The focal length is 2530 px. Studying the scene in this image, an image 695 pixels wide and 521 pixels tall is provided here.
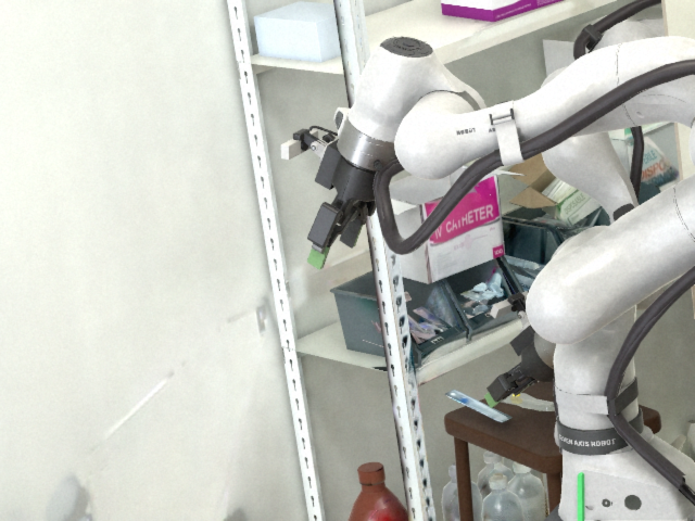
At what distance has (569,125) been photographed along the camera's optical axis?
322.5 cm

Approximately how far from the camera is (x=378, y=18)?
14.840 feet

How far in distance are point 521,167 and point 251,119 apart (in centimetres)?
60.9

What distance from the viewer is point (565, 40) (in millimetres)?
4835

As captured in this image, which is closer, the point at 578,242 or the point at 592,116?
the point at 592,116

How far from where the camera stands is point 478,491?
4.725 metres

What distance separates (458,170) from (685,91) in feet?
4.319

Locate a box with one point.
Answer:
[305, 42]

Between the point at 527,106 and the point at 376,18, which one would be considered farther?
the point at 376,18

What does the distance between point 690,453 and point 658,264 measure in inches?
82.14

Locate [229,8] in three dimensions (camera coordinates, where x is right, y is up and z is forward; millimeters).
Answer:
(-202, 433, 4335)

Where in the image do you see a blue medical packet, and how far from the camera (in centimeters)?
(458,395), 413.8 centimeters

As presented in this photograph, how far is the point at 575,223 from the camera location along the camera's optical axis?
4.648m

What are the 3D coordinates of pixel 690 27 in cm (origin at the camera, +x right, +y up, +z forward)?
(47.7, 32.5, 352.5)

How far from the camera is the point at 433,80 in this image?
11.049 feet

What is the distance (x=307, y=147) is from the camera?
3.514 metres

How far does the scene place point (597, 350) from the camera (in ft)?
11.295

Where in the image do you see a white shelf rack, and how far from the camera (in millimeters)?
(450, 42), 4273 millimeters

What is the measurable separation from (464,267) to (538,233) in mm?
241
